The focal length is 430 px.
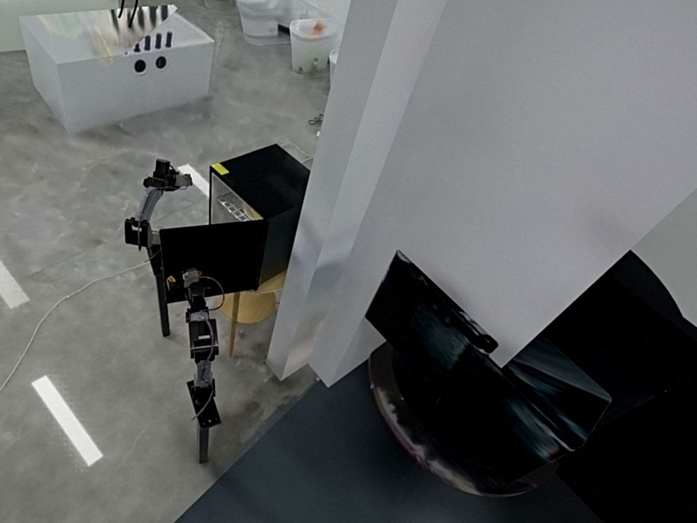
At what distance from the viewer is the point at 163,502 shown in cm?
207.1

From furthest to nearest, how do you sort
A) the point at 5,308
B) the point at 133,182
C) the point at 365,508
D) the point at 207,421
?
the point at 133,182
the point at 5,308
the point at 365,508
the point at 207,421

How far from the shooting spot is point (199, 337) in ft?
8.80

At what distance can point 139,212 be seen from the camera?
1.75m

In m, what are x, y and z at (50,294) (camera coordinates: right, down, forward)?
(-1.822, 0.202, 2.618)

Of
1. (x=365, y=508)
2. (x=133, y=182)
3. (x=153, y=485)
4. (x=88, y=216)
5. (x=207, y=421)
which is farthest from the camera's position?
(x=133, y=182)

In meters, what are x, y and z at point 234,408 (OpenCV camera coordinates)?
(-0.653, 0.844, 2.448)

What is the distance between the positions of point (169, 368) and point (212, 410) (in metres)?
0.95

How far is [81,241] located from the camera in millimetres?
2922

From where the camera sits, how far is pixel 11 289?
2.58m

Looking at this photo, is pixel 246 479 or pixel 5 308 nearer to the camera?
pixel 246 479

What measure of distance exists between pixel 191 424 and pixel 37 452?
70.2 centimetres

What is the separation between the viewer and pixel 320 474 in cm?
233.6

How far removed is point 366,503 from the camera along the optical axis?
2.30 meters

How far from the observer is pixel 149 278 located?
286.6 cm

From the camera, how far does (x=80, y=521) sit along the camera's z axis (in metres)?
1.95

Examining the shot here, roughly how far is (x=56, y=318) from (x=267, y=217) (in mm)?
1644

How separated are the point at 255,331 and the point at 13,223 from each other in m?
1.79

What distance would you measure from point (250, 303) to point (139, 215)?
102.4 centimetres

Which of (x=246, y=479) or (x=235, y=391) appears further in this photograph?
(x=235, y=391)

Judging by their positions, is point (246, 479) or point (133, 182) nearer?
point (246, 479)

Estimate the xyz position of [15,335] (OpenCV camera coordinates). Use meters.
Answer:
(-1.872, 0.416, 2.408)

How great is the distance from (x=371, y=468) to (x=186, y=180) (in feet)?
6.04
